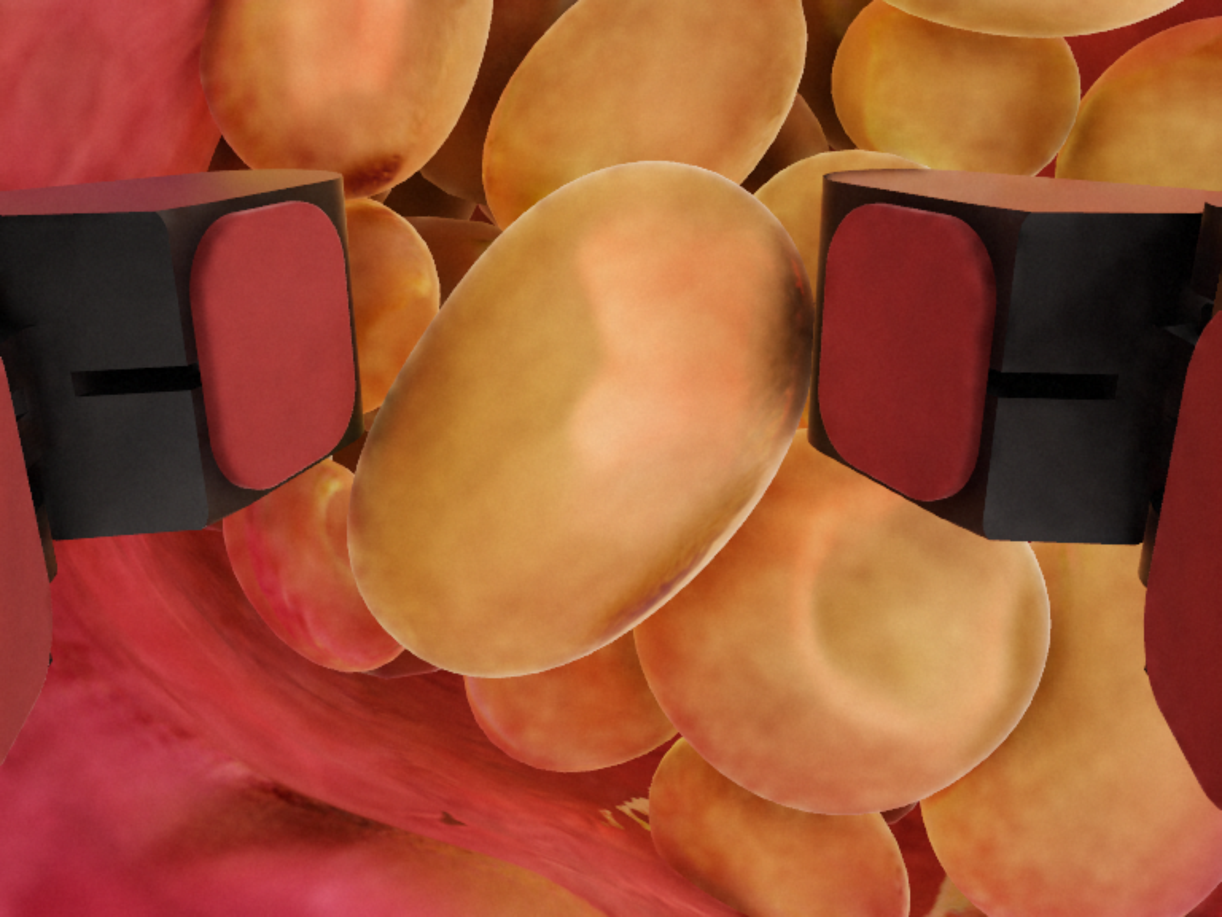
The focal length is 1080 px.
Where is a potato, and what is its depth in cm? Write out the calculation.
Location: (506, 446)
Endpoints: (419, 657), (751, 192)
Apparent size = sqrt((751 - 419)**2 + (657 - 192)**2) = 571 px
Actual size ~ 8.3 cm
Distance = focal length * actual size / apparent size = 1080 * 8.3 / 571 = 15.7 cm
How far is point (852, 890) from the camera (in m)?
0.202
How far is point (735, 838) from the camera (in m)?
0.207
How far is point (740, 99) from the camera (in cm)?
19.4
